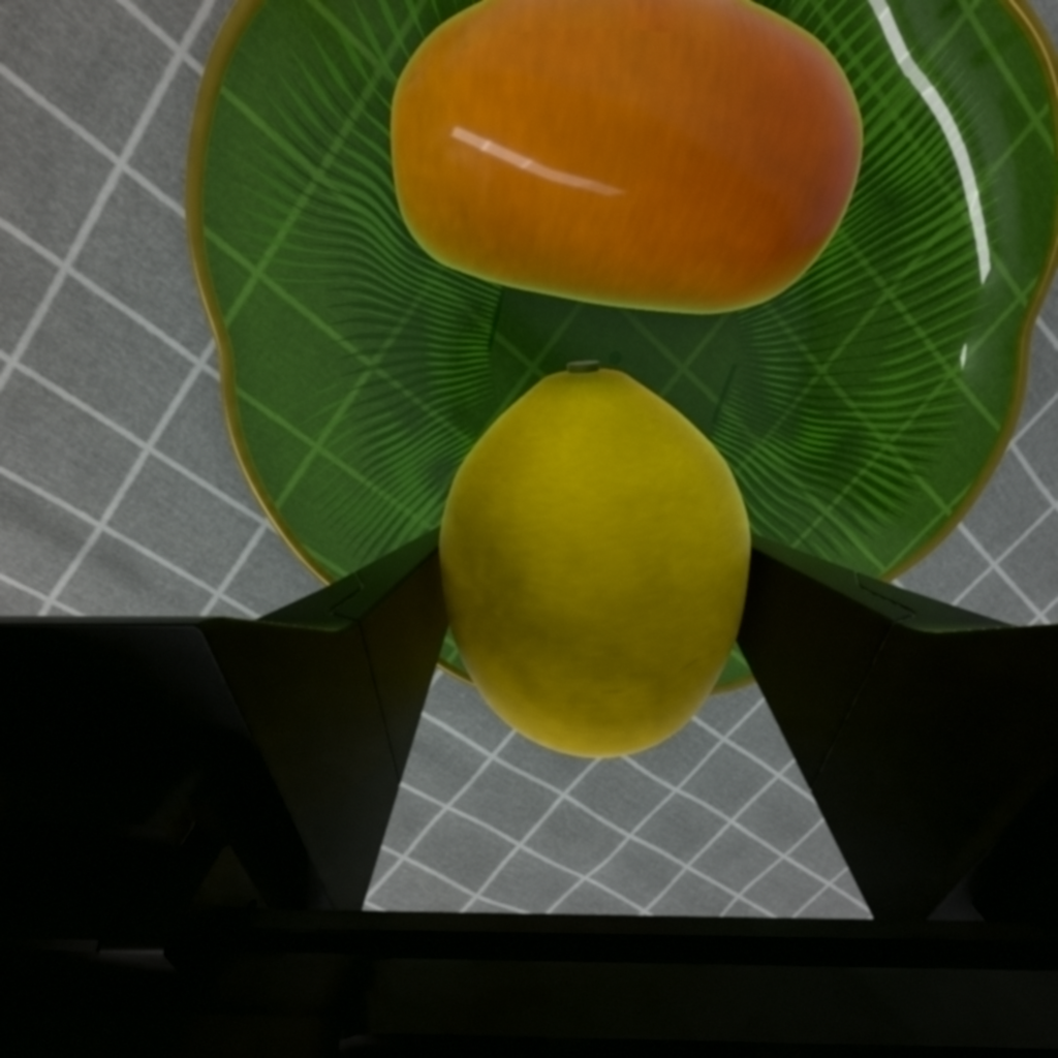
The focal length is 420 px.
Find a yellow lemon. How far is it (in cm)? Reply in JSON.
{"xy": [653, 518], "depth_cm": 6.2}
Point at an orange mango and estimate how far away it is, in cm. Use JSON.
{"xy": [647, 178], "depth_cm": 8.7}
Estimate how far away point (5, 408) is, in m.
0.147
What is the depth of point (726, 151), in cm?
8.6
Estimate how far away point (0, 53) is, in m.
0.123
